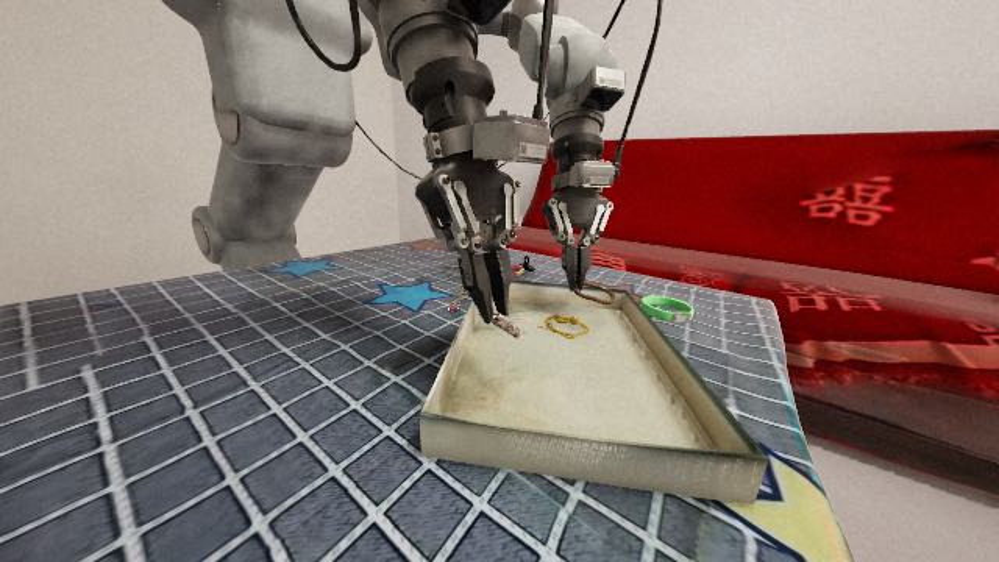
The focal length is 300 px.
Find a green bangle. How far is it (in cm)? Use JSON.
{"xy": [682, 306], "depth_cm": 46.1}
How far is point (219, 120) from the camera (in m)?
0.55
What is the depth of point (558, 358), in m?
0.31
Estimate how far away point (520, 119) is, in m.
0.19
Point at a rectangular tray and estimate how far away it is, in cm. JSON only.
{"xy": [615, 373], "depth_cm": 29.4}
